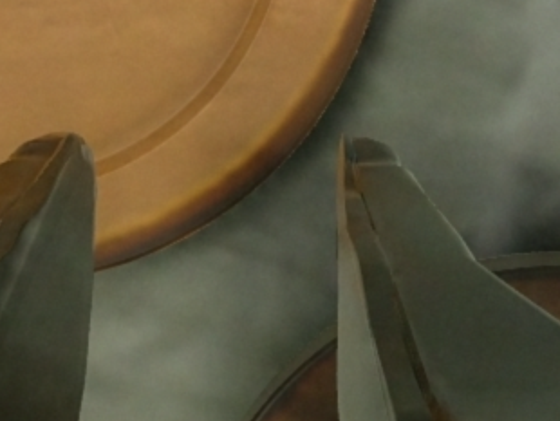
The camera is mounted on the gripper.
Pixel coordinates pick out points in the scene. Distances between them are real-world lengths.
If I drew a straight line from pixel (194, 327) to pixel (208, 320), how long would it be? approx. 0.2 cm
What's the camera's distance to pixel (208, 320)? approx. 19.4 cm
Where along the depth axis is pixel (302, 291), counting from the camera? approx. 19.3 cm
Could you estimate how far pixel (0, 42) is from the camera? approx. 17.8 cm
